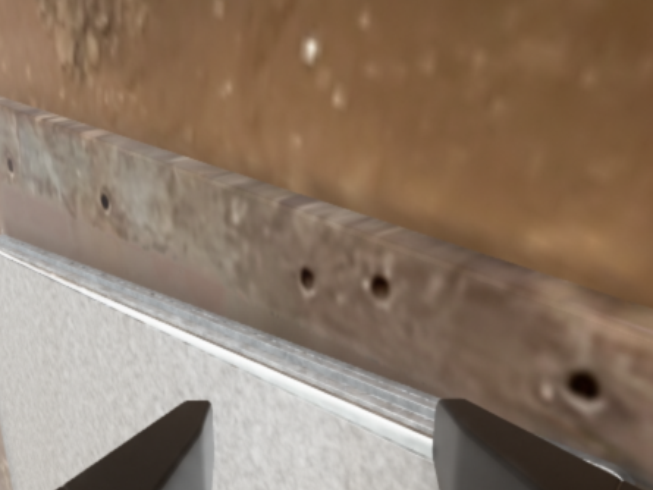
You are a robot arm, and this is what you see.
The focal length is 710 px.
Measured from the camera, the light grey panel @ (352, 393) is 14.9 cm away.
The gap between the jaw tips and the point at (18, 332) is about 23.6 cm.
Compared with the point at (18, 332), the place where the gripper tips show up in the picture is lower.
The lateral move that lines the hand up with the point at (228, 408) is 2.0 cm left.
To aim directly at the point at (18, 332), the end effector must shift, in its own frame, down.
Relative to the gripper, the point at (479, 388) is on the right.
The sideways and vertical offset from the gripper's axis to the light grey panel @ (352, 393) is 0.9 cm right and 1.1 cm down.
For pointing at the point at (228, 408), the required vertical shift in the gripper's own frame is down.
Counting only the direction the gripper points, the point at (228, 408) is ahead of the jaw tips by 6.5 cm.
